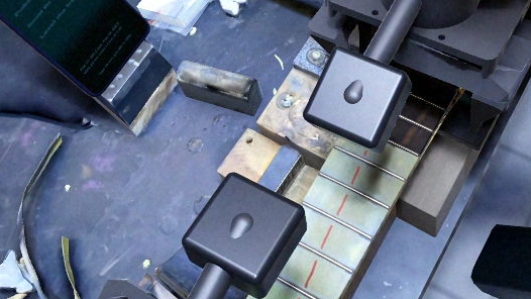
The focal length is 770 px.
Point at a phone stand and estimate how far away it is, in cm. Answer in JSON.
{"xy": [140, 101], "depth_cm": 61.0}
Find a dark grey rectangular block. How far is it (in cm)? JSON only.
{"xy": [247, 93], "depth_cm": 59.5}
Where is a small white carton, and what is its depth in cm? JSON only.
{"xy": [167, 4], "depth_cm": 66.9}
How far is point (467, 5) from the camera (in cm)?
41.2
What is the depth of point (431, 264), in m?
0.544
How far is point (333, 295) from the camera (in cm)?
44.4
